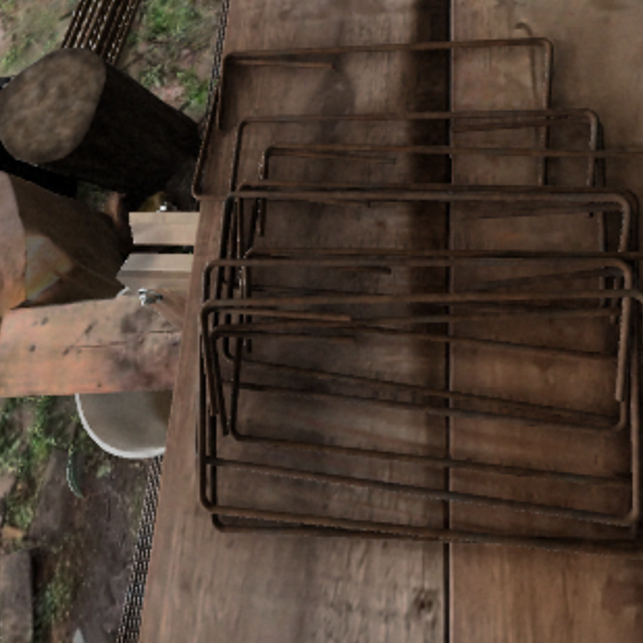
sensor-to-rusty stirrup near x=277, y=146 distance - 232 millimeters.
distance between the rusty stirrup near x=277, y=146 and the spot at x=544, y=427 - 207 millimeters.
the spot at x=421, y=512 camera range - 194 millimeters.
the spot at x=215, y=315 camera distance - 241 millimeters.
